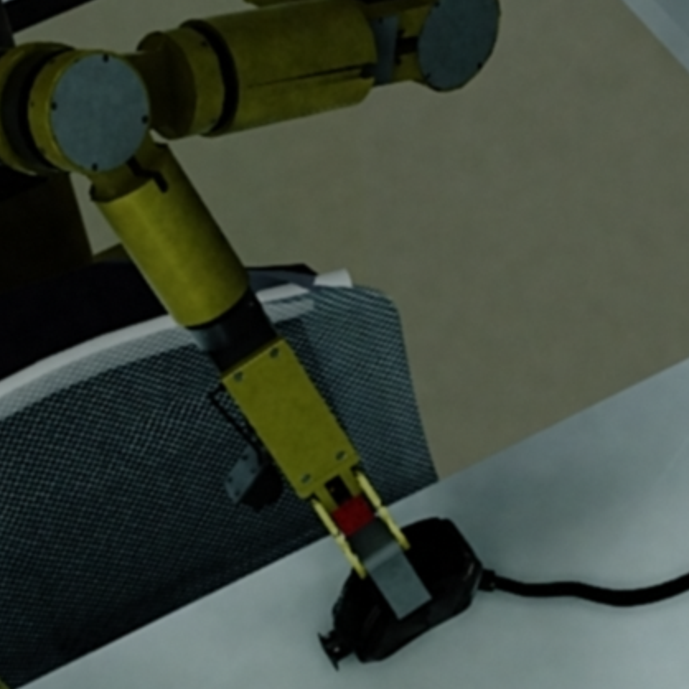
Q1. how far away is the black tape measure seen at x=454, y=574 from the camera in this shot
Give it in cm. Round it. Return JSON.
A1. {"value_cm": 105}

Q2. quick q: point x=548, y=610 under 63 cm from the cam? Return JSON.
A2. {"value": false}

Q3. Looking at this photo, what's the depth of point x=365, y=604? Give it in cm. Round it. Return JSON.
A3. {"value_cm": 104}

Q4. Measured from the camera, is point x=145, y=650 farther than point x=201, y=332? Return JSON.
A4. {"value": true}

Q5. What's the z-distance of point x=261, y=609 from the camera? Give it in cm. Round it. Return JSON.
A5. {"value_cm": 112}

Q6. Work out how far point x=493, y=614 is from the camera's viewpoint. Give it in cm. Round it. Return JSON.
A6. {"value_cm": 111}

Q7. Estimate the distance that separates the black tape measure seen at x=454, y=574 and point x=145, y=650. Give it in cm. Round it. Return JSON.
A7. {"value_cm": 21}

